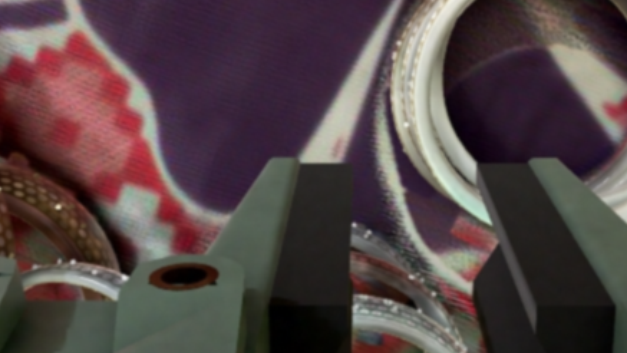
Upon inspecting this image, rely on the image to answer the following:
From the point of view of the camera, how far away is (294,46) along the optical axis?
0.747 ft

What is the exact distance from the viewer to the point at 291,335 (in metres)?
0.093

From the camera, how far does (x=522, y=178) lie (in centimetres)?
13.0

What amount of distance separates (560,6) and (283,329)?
0.494ft

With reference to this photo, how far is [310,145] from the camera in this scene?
0.234m

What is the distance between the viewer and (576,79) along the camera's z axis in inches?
8.81

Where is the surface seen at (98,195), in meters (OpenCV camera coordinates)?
(-0.053, 0.005, 0.240)

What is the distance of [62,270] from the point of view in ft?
0.698

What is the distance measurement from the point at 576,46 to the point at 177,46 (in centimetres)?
9.4

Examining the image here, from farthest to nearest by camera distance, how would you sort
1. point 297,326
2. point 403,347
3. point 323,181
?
point 403,347
point 323,181
point 297,326

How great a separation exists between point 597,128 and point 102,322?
167 mm

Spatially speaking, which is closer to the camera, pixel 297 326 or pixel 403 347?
pixel 297 326

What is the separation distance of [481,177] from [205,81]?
11.4 centimetres

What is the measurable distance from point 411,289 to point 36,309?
0.470 ft

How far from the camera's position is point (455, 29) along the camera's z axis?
22.3 cm

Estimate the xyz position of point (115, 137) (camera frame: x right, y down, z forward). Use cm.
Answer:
(-4.8, -1.0, 23.7)

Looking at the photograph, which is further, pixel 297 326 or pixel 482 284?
pixel 482 284

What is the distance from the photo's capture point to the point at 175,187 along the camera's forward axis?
0.787 feet

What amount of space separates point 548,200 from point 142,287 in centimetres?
5.9

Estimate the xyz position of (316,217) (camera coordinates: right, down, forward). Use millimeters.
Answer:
(0, 5, 116)

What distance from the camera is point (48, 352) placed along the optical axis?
0.266ft

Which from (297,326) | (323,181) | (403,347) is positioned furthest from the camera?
(403,347)
